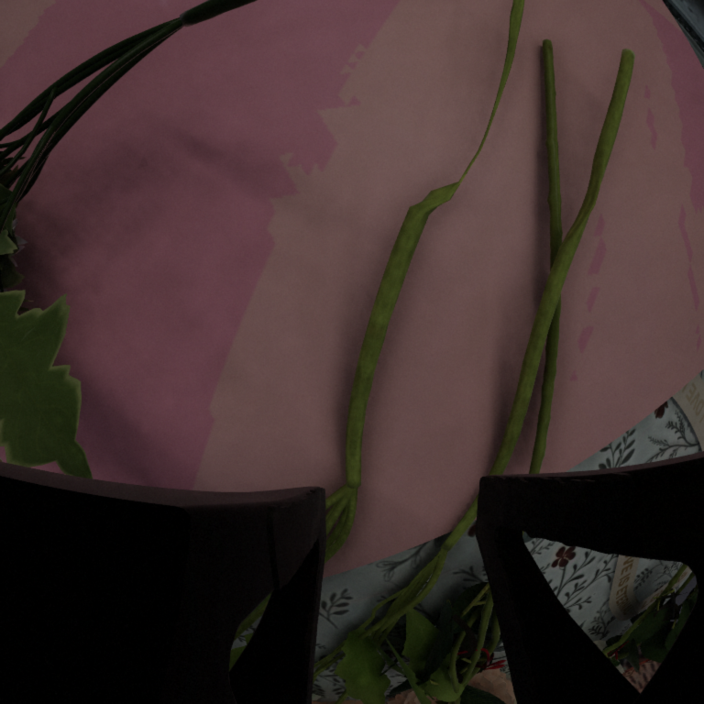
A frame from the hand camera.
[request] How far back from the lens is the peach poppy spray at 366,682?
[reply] Looks like 5.6 inches.
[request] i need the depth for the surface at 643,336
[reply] Maybe 5.3 inches.
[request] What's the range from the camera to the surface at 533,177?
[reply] It's roughly 4.8 inches from the lens.
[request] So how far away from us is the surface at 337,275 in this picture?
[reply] 5.0 inches.
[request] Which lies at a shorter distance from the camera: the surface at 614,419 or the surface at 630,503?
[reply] It looks like the surface at 630,503 is nearer.
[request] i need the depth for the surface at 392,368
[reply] It's 5.3 inches away.
